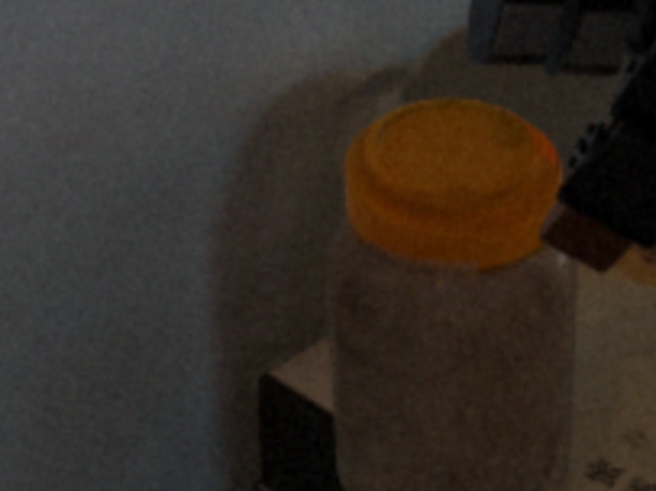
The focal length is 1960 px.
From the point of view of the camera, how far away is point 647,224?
1.985 feet

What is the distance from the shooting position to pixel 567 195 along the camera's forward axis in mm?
615

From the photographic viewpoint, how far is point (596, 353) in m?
0.950

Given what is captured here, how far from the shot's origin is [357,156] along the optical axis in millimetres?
796

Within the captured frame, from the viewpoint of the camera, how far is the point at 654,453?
2.891 ft

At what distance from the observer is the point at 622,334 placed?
96.2 cm

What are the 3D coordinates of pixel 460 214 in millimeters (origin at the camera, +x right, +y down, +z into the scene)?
(52, -12, 762)

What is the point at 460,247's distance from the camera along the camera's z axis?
2.503ft

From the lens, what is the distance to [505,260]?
2.526 ft

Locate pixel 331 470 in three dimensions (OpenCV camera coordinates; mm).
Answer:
(2, 106, 930)

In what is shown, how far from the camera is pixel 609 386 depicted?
0.927 m

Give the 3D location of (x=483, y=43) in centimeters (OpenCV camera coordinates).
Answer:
(5.9, -7.7, 74.6)
